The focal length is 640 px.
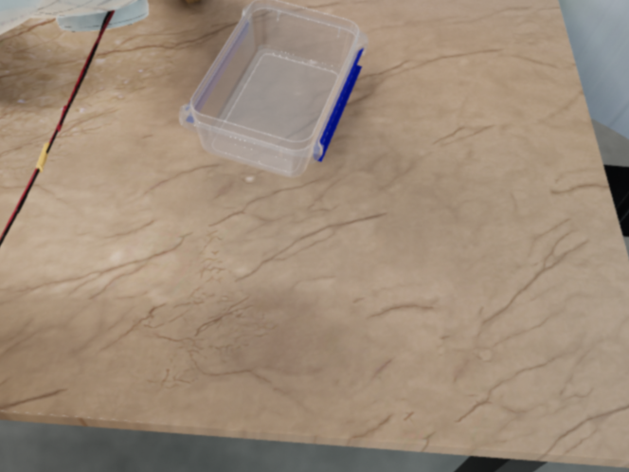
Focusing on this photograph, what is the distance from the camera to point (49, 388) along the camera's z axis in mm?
516

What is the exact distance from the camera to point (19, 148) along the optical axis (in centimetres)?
64.7

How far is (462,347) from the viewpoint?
56.1 centimetres

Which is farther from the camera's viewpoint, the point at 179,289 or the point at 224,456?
the point at 224,456

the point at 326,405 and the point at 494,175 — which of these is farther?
the point at 494,175

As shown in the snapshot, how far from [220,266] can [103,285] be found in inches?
4.07

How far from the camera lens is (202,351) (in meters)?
0.54

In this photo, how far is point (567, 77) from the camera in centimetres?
76.6

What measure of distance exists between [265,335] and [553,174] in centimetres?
35.5

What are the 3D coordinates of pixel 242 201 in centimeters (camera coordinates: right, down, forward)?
(-7.0, -3.4, 63.1)

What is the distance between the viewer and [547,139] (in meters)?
0.71

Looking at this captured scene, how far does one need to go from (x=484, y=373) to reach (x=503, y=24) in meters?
0.48

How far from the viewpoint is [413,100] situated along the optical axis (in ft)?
2.38

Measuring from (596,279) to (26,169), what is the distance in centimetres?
56.4

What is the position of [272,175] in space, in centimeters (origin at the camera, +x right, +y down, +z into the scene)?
(-4.3, -6.1, 65.1)

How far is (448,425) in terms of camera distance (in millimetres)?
522

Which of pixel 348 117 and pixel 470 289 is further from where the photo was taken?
pixel 348 117
